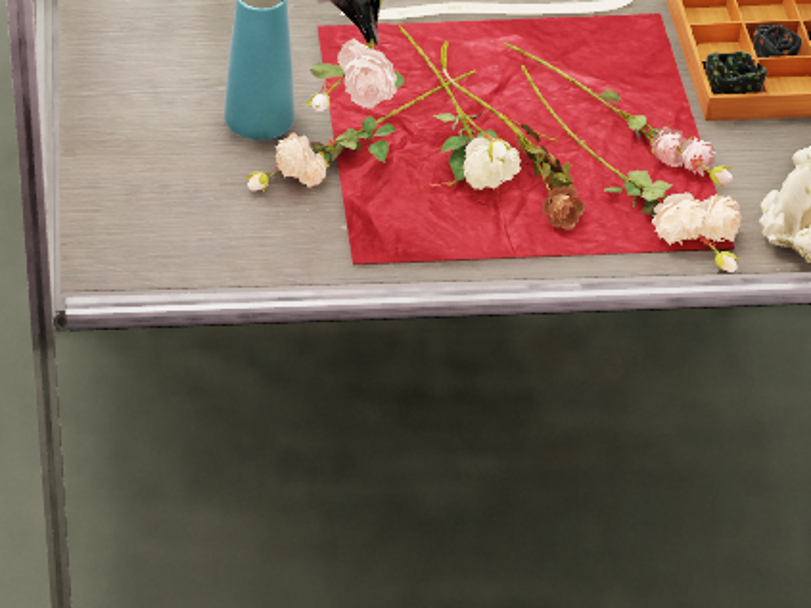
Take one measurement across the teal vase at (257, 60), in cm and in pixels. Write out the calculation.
True size ≈ 8.9 cm
Edges: (228, 60), (291, 60)
Size in the image = 291 - 228 = 63 px
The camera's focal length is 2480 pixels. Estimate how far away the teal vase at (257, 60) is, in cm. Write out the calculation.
Depth = focal length · true size / size in the image = 2480 · 8.9 / 63 = 350.3 cm
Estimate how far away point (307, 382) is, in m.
4.244
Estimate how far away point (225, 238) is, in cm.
338.9
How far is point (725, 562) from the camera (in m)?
3.952
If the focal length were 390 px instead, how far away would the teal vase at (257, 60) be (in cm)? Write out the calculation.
Depth = focal length · true size / size in the image = 390 · 8.9 / 63 = 55.1 cm
